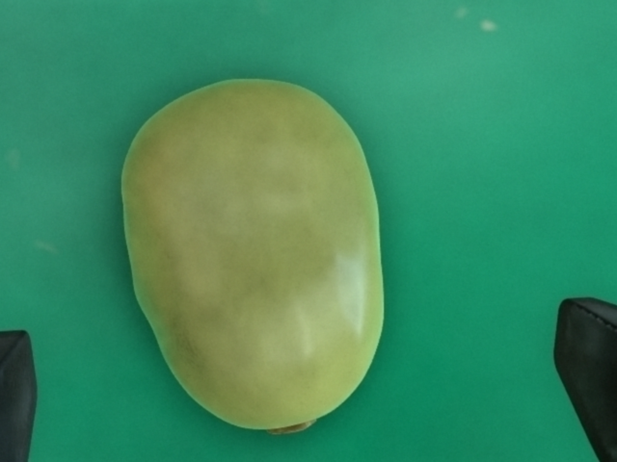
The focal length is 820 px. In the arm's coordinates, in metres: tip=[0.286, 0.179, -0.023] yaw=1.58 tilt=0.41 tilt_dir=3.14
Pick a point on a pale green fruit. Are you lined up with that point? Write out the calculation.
Pale green fruit: at (249, 253)
Where the gripper would land: (286, 347)
Gap right in the image: about -0.005 m
Gap up in the image: about 0.015 m
Image right, in the arm's axes = (cos(yaw), sin(yaw)) = (cos(1.58), sin(1.58)) = (-0.009, 1.000)
Image up, in the arm's axes = (-sin(yaw), cos(yaw)) = (-1.000, -0.009)
Move = gap right * image right + gap up * image up = -0.005 * (-0.009, 1.000) + 0.015 * (-1.000, -0.009) = (-0.015, -0.005) m
Goal = tip + move = (0.286, 0.179) + (-0.015, -0.005) = (0.271, 0.174) m
Distance to move = sqrt((-0.015)^2 + (-0.005)^2) = 0.016 m
Lined up (within 0.02 m)? 0.016 < 0.02, so yes
